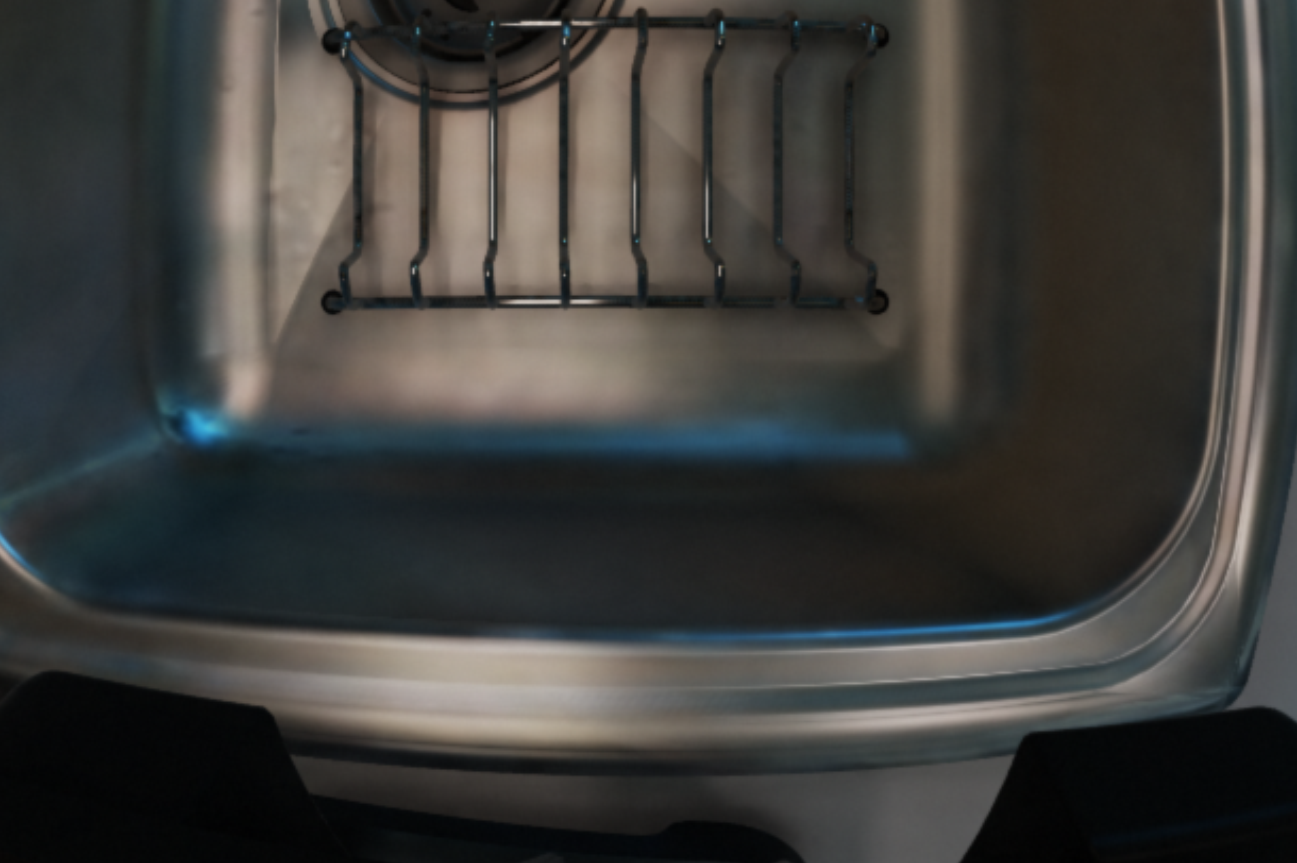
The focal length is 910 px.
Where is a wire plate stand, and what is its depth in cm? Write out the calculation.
Pixel: (330, 43)
Endpoints: (604, 17), (604, 307)
Size in the image = 307 - 17 = 290 px
Real size ≈ 10.4 cm
Depth = focal length · real size / size in the image = 910 · 10.4 / 290 = 32.6 cm
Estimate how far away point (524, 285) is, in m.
0.331
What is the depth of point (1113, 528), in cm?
23.1
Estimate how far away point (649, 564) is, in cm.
25.4
